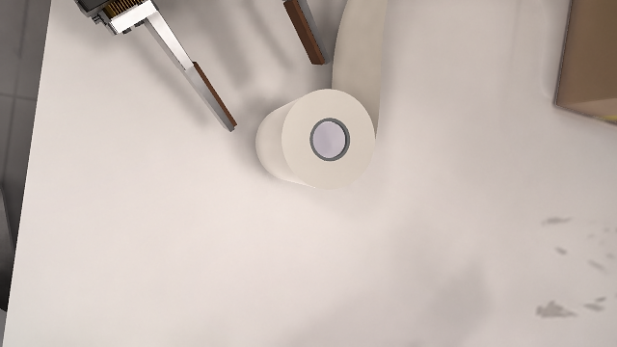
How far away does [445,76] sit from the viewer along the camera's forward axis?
1.175 feet

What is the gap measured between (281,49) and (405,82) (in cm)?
11.9

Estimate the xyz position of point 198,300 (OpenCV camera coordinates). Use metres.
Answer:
(-0.087, 0.100, 0.295)

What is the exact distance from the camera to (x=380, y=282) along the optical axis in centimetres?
34.6

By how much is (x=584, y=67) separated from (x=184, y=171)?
400mm

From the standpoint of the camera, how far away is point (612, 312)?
44.9 cm

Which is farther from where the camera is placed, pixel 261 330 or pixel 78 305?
pixel 261 330

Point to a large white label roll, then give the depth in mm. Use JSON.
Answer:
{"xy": [335, 136], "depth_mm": 251}

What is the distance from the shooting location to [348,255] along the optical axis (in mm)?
334

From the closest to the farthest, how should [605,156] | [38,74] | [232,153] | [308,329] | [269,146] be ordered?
[269,146] → [232,153] → [308,329] → [605,156] → [38,74]

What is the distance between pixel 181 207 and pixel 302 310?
13.5 cm

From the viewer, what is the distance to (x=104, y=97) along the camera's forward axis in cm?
26.7

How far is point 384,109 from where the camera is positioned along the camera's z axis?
0.34 m

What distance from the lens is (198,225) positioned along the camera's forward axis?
292 millimetres

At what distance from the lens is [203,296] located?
11.65 inches

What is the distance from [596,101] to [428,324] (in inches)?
10.77

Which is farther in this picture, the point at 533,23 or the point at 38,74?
the point at 38,74

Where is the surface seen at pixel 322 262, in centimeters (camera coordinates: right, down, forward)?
(1.2, 7.8, 32.7)
